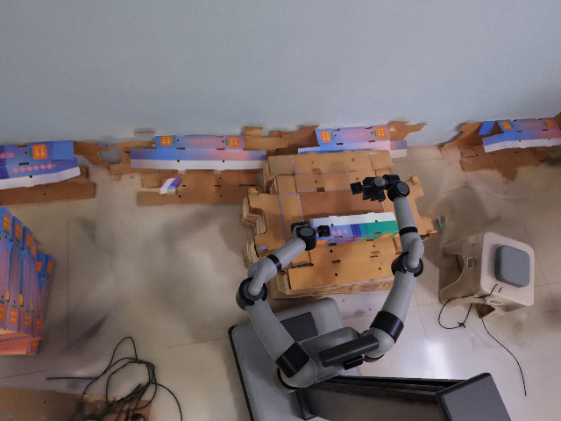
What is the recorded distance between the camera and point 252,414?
1.581 metres

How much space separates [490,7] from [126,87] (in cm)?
131.5

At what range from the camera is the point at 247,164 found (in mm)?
1889

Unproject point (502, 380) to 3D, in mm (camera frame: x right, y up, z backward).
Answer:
(1082, -826, -1988)

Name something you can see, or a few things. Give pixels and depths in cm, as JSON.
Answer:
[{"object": "cardboard box", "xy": [182, 153], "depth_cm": 180.5}, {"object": "stacked box", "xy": [25, 309], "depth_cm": 145.3}, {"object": "beige plastic stool", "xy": [482, 260], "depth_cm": 185.3}]

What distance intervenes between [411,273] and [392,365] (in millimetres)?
792

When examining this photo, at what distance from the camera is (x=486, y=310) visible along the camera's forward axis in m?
2.105

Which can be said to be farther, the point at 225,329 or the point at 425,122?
the point at 425,122

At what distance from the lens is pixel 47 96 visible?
4.773 ft

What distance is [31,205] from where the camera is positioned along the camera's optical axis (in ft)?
6.015

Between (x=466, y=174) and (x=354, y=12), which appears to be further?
(x=466, y=174)

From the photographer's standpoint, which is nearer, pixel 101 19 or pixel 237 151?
pixel 101 19

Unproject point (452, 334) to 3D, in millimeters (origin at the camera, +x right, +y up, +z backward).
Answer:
(852, -614, -2020)

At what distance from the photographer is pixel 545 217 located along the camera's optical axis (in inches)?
94.43

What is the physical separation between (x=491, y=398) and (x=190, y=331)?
4.391ft

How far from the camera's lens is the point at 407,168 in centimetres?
232.4

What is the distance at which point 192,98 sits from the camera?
1.609 meters

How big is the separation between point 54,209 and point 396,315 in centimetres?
153.8
